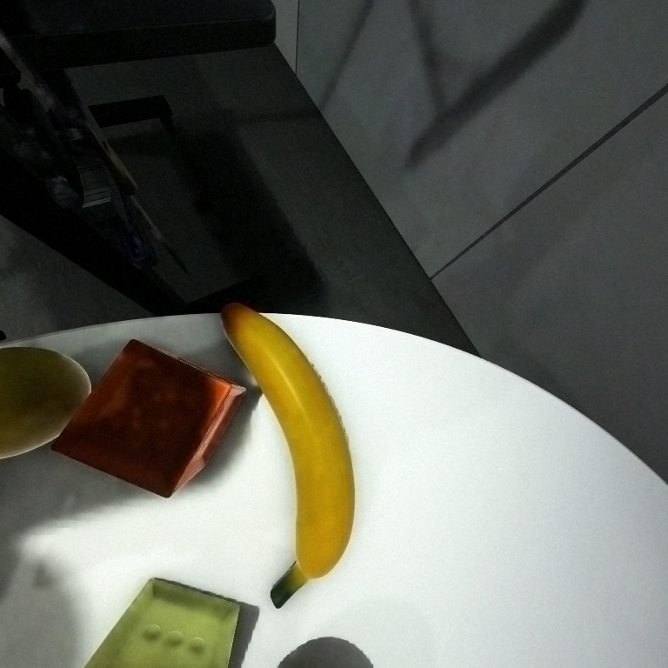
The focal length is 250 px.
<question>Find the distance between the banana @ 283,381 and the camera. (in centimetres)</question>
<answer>about 14.8 centimeters</answer>
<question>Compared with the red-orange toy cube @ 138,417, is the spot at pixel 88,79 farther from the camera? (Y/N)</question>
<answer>Y</answer>
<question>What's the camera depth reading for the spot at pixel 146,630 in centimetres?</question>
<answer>about 11.7 centimeters</answer>
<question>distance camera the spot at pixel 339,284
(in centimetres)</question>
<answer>about 103.3 centimeters</answer>
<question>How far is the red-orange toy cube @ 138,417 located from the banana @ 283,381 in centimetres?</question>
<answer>about 7.0 centimeters</answer>
